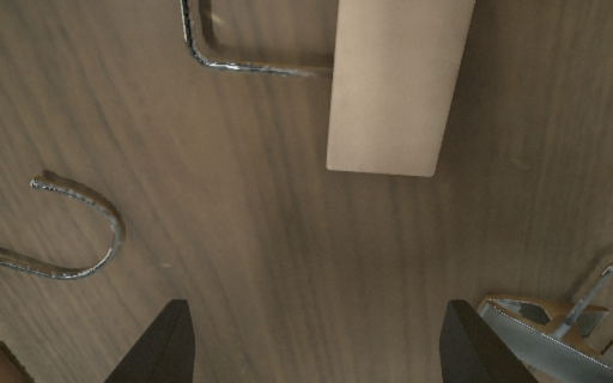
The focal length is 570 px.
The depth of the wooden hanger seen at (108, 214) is 17.8 cm.
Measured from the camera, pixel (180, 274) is 20.3 cm away.
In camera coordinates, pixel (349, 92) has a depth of 13.1 cm.
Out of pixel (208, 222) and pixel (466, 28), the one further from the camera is pixel (208, 222).
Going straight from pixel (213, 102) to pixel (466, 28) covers 7.1 cm.
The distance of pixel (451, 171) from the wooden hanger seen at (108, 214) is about 10.7 cm.
